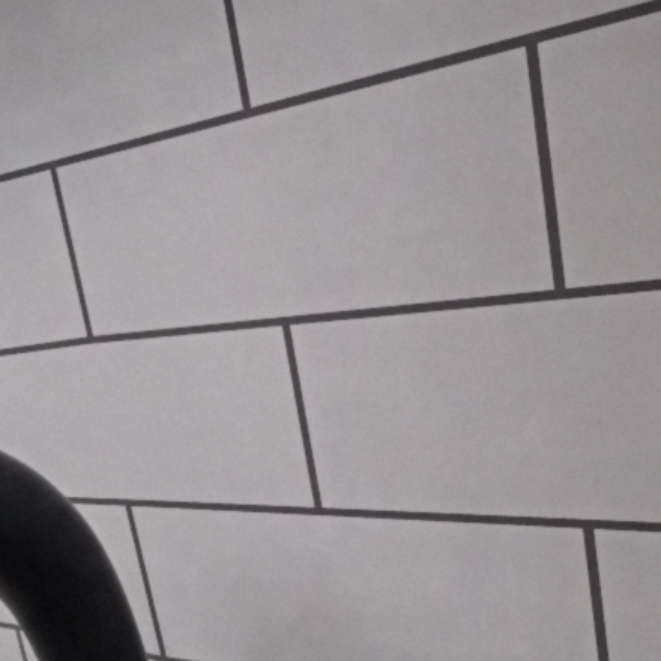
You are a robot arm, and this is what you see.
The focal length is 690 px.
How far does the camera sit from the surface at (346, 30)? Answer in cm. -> 10.8 centimeters
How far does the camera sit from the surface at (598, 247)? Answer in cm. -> 9.7 centimeters
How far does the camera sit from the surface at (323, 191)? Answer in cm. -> 11.5 centimeters
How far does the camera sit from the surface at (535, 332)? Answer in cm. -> 10.3 centimeters
